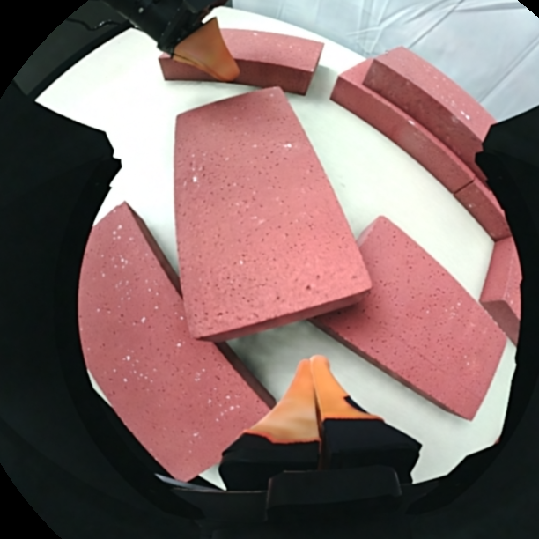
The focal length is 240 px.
Where's the red brick at pixel (x=242, y=192) relative to you, gripper frame, all three ways? Round it. Left: 5 cm, up: 10 cm and forward: 7 cm.
Relative to my gripper, is the point at (x=449, y=300) on the left or the right? Right.
How would the gripper need to translate, in its own coordinates, for its tips to touch the point at (x=488, y=188)? Round it. Right: 26 cm, up: 14 cm and forward: 18 cm.
